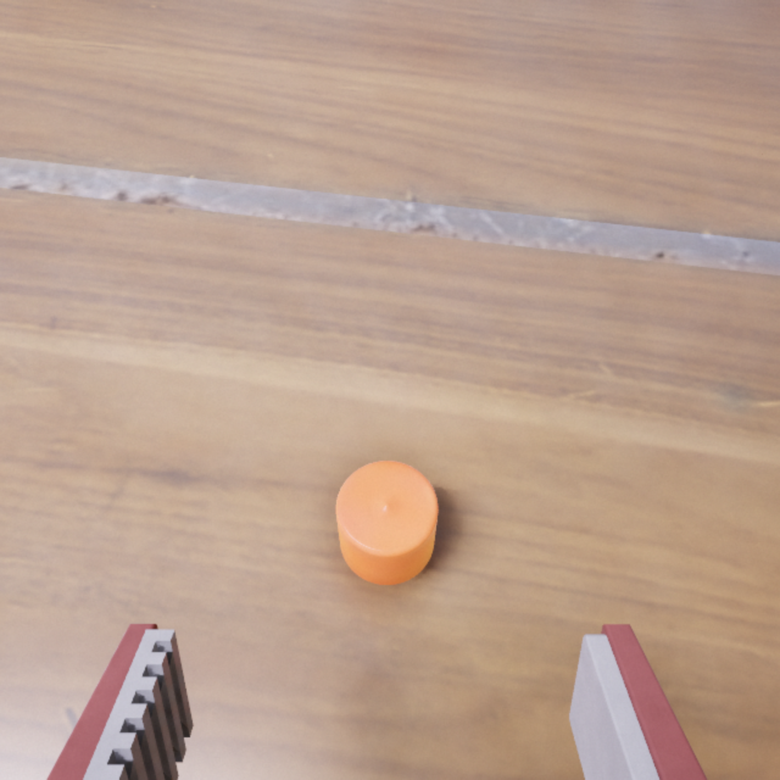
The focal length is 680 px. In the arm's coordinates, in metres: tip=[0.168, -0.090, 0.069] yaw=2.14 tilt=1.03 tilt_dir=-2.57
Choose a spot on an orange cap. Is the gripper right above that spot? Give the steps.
Orange cap: pixel (371, 510)
Where the gripper would land: (383, 732)
Gap right in the picture ≈ -0.003 m
Gap up in the picture ≈ 0.048 m
Picture right, in the arm's axes = (cos(yaw), sin(yaw)) = (cos(2.14), sin(2.14)) = (-0.539, 0.842)
Picture up, in the arm's axes = (-sin(yaw), cos(yaw)) = (-0.842, -0.539)
Move = gap right × picture right + gap up × picture up = -0.003 × (-0.539, 0.842) + 0.048 × (-0.842, -0.539) = (-0.039, -0.028) m
New position = tip + move = (0.168, -0.090) + (-0.039, -0.028) = (0.129, -0.118) m
Distance to move = √((-0.039)² + (-0.028)²) = 0.048 m
Lined up (within 0.02 m)? 0.048 ≥ 0.02, so no
